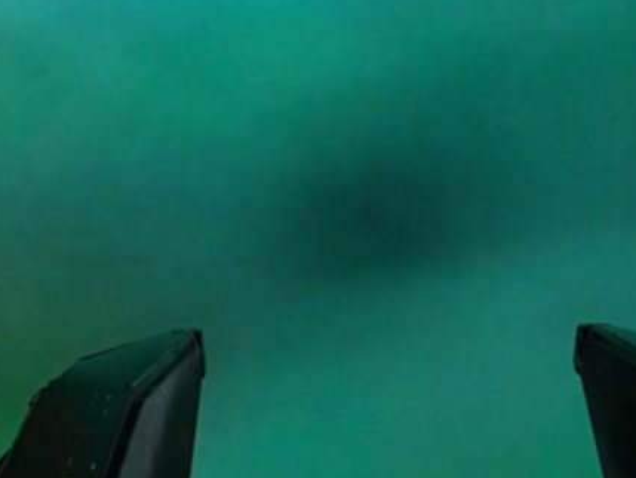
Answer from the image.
[request] Quick one: depth of the spot at pixel (575, 129)?
[A] 12 centimetres [B] 26 centimetres
[reply] [A]
[request] Please report the distance between the lens and the spot at pixel (411, 88).
[A] 21 centimetres [B] 12 centimetres
[reply] [B]
[request] What's the camera's distance to the spot at pixel (169, 101)?
[A] 3 centimetres [B] 11 centimetres [C] 1 centimetre [D] 6 centimetres
[reply] [B]
[request] Compute the depth of the spot at pixel (378, 104) in camera coordinates.
[A] 12 centimetres [B] 24 centimetres
[reply] [A]
